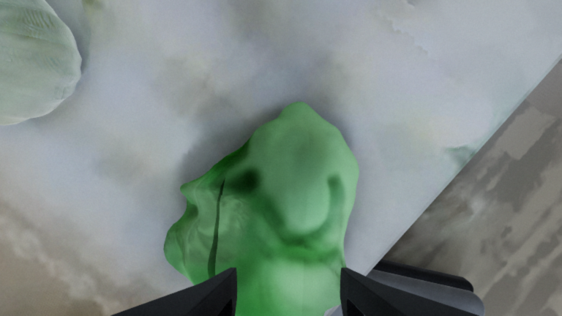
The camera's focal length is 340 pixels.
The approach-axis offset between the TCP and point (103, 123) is 108 millimeters.
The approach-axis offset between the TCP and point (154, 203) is 103 millimeters.
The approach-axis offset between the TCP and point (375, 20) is 117 millimeters.
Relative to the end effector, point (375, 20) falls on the right.
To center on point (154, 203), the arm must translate left.
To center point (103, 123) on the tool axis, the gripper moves 131 millimeters to the left and 57 millimeters up.
